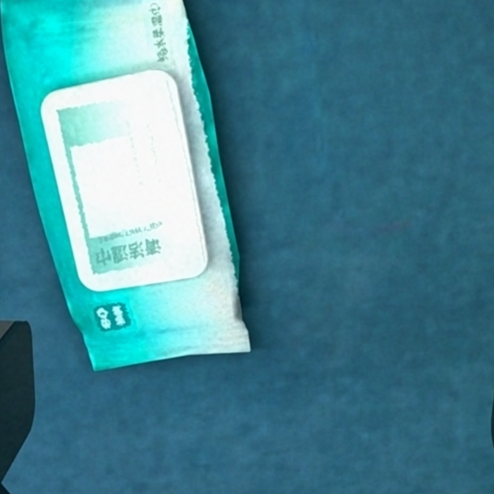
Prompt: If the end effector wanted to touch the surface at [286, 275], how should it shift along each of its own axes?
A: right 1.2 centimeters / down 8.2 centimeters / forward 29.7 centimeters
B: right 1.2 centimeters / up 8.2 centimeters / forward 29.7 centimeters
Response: A: right 1.2 centimeters / down 8.2 centimeters / forward 29.7 centimeters

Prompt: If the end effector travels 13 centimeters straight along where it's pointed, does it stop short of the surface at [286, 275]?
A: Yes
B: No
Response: A: Yes

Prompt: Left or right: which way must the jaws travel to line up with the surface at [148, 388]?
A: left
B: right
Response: A: left

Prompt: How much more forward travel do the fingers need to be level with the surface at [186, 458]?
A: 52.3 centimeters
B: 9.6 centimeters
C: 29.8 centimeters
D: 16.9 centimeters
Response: C: 29.8 centimeters

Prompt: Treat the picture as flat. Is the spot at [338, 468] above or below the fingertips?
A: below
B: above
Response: A: below

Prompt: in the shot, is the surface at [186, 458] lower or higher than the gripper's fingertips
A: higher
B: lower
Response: B: lower

